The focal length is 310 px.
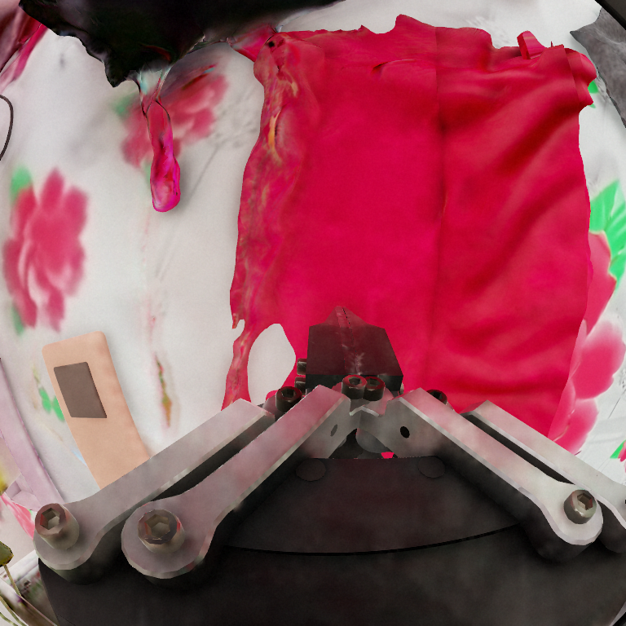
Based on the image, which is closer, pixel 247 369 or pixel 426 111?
pixel 426 111

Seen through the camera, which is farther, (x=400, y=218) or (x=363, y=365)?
(x=400, y=218)

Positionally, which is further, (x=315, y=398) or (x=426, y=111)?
(x=426, y=111)

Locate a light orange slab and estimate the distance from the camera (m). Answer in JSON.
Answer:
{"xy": [85, 360], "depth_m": 0.154}

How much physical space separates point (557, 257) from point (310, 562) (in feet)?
0.387

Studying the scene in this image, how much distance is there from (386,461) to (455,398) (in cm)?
9.8

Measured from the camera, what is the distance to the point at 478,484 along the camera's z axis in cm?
3.6

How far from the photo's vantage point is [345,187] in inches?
5.15

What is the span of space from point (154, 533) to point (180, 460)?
1.2 centimetres

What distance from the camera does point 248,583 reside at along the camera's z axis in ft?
0.081

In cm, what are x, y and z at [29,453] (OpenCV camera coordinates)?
(-28.5, 14.2, 19.0)

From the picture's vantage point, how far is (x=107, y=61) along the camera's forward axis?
0.096 m

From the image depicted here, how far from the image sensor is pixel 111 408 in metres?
0.158

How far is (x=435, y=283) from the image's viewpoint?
0.424 ft

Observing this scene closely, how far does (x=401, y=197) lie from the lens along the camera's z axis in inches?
5.03

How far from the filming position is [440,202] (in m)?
0.124

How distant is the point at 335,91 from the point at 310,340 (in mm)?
122

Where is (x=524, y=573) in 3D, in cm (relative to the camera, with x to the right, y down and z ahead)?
(2.7, 3.4, 2.2)
